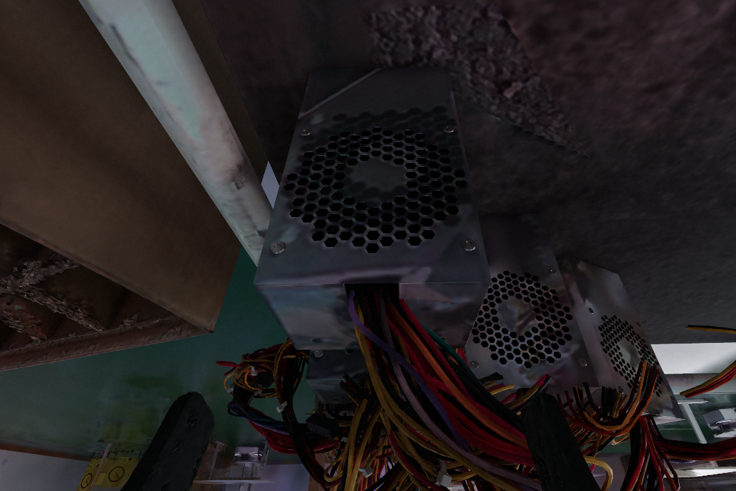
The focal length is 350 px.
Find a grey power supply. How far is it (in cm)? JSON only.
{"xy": [363, 206], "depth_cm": 14.7}
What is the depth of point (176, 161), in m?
0.28
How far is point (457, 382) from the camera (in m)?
0.12
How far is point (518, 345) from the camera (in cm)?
24.5
